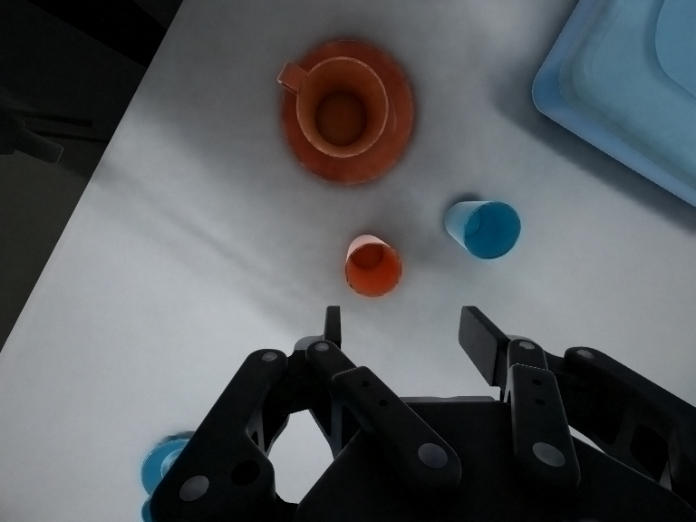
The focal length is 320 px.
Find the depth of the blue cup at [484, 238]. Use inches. Approximately 10.0in.
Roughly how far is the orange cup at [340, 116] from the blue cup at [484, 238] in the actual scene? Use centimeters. Estimated: 14.8cm.
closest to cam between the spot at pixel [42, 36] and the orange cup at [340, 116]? The orange cup at [340, 116] is nearer the lens.
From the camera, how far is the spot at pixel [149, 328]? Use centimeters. Looks like 28.6cm.
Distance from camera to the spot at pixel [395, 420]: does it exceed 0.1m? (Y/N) N
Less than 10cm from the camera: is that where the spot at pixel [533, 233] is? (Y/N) N
